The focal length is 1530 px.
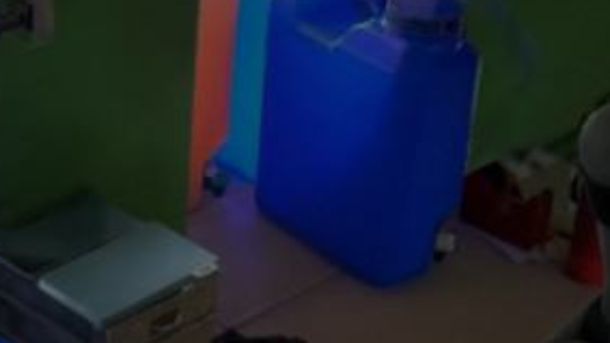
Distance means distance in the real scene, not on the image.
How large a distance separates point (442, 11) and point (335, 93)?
0.623ft

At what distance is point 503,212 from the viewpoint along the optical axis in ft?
7.820

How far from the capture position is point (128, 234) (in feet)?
5.719

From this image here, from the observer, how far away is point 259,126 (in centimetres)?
233.8

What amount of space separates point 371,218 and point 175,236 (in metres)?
0.490

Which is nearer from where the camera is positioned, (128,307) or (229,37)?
(128,307)

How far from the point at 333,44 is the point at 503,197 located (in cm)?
40.3

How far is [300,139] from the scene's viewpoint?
2257 mm

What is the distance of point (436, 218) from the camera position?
87.28 inches

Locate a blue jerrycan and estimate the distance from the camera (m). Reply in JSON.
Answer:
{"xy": [369, 117], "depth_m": 2.124}

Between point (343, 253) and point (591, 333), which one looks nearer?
point (591, 333)

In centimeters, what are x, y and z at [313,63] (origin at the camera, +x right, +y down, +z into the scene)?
(1.2, -15.4, 219.1)

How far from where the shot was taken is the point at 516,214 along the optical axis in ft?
7.788

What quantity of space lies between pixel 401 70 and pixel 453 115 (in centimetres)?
12.4

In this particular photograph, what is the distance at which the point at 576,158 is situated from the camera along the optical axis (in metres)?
2.262

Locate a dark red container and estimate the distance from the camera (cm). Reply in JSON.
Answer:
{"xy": [518, 221], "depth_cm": 236.6}

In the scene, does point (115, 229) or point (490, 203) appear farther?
point (490, 203)

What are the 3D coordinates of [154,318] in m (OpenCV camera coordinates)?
(-0.164, 0.159, 1.661)

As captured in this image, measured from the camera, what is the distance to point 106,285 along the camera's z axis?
5.396 ft
